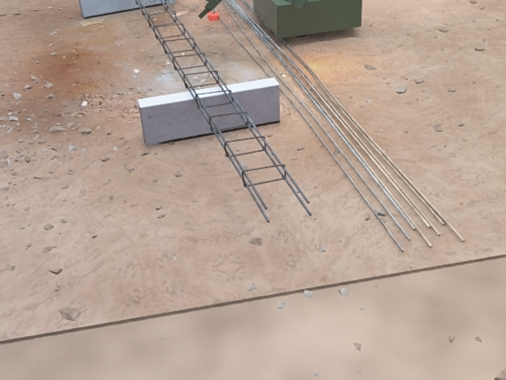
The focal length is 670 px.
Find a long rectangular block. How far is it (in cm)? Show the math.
Position in the image: (172, 125)
Edge pixels: (171, 94), (179, 140)
Size in pixels = sqrt((179 - 171)^2 + (140 - 94)^2) = 47 px
Physical size: about 20.4 cm
Depth = focal length * physical size / size in pixels = 670 * 20.4 / 47 = 290.8 cm
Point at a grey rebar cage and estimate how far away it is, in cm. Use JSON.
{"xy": [230, 157], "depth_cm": 237.5}
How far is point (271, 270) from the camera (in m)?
2.163
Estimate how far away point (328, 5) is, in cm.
371.3
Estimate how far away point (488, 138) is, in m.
2.875
